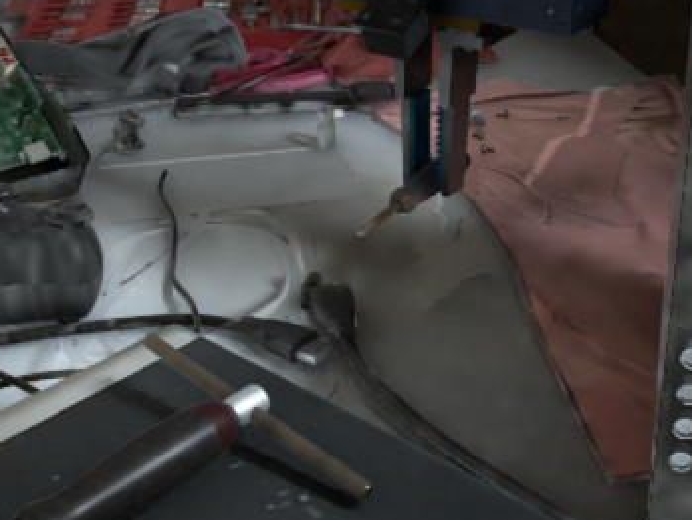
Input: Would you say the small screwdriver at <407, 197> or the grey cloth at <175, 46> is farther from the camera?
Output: The grey cloth, it's more distant.
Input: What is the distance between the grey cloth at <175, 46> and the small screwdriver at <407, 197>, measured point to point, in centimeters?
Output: roughly 34.5 centimeters
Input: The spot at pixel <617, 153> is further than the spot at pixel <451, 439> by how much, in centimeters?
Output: The spot at pixel <617, 153> sits 27.9 centimeters further back.
